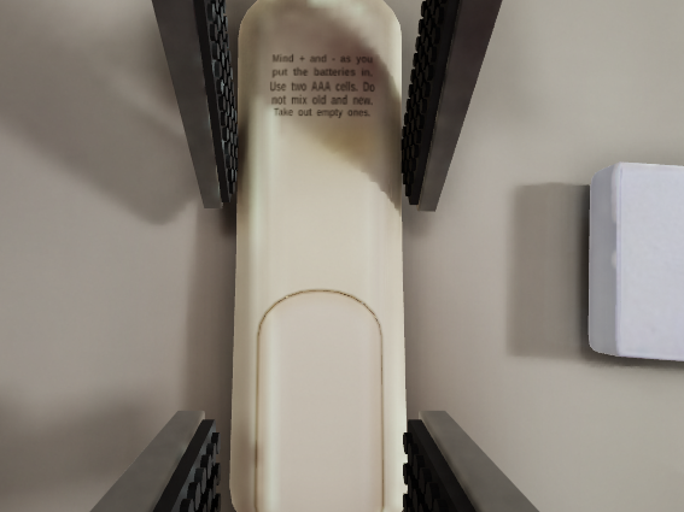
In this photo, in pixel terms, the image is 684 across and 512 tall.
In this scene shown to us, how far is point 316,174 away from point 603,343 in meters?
0.084

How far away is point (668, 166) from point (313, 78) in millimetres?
92

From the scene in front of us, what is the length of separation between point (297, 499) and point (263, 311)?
0.043 meters

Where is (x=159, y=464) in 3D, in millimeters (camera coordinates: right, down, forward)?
(-23, 26, 64)

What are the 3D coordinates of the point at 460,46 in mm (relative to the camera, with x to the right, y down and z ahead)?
(23, -41, 101)

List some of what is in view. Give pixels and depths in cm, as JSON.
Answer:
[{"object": "cream remote control", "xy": [294, 98], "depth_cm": 13.0}, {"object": "cream battery cover", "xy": [300, 447], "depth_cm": 12.1}]

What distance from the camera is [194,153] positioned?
11.5cm

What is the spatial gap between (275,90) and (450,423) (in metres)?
0.090

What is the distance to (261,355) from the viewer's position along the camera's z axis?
12.3 centimetres

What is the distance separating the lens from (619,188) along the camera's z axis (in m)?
0.133

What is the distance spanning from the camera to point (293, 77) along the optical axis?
0.131m

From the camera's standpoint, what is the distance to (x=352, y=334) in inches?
4.89

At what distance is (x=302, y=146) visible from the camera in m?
0.130

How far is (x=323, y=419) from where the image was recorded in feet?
0.400

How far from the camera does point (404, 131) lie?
0.438 feet
